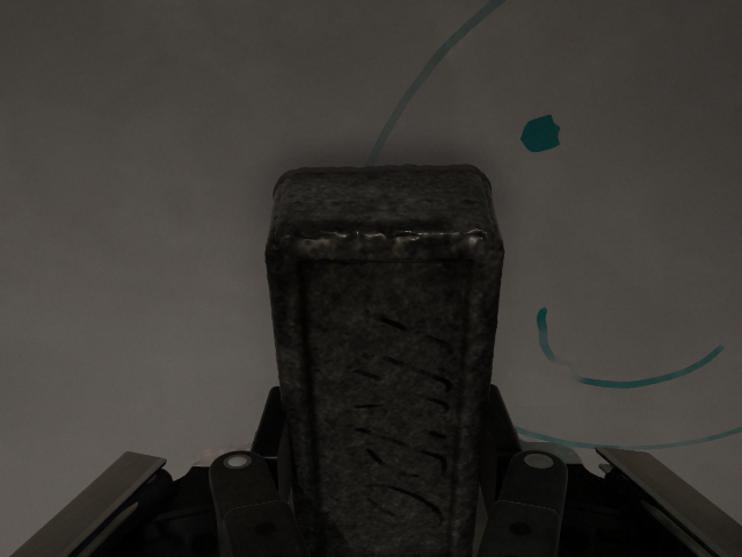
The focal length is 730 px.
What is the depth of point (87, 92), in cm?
17.3
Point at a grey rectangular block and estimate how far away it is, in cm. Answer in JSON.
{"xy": [366, 381], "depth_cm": 17.3}
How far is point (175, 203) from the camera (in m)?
0.190
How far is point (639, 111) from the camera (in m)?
0.177
